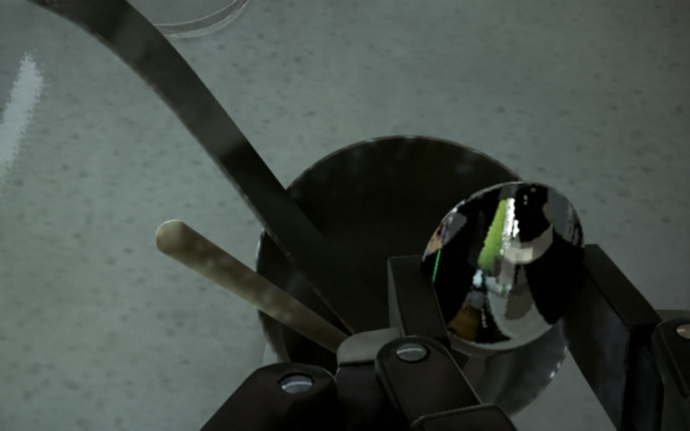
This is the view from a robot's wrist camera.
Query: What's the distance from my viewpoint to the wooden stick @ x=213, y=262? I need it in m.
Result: 0.157 m
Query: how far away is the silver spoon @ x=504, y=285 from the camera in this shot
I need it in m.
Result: 0.152 m
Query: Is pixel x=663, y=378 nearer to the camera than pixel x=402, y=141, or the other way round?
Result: pixel x=663, y=378
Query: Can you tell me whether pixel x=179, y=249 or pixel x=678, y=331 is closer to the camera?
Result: pixel x=678, y=331
